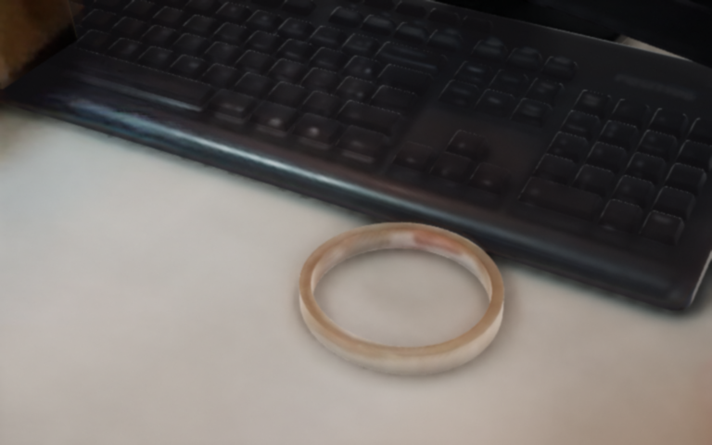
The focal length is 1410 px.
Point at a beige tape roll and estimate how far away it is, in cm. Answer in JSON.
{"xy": [390, 239], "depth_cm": 64.0}
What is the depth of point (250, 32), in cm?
75.4
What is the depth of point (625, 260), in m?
0.618
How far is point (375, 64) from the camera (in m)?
0.725
